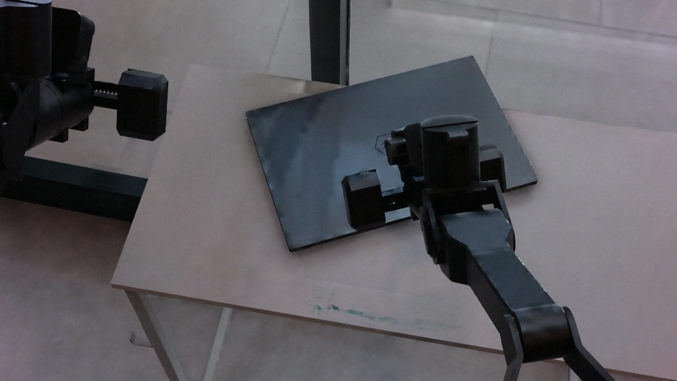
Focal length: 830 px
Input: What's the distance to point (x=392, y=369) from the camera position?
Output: I'd say 1.840 m.
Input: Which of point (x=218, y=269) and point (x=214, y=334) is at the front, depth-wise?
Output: Going with point (x=218, y=269).
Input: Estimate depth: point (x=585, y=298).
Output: Around 1.128 m.
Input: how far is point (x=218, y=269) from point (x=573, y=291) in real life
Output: About 0.487 m apart.
